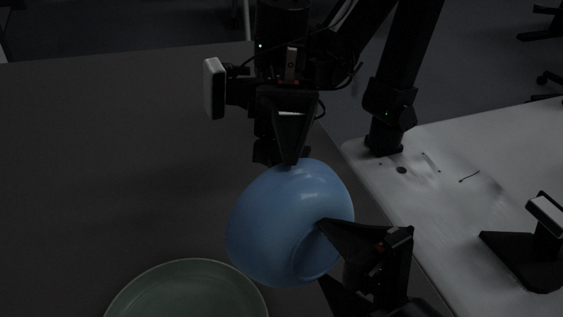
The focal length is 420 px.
How far back from the lens is point 71,174?
a) 71.3 centimetres b) 49.9 centimetres c) 34.9 centimetres
a
which of point 153,156 and the blue bowl located at 274,253 does the camera see from farther away
a) point 153,156 b) the blue bowl located at 274,253
a
Distance, the blue bowl located at 274,253 to point 276,38?
a) 23.6 centimetres b) 16.8 centimetres
a
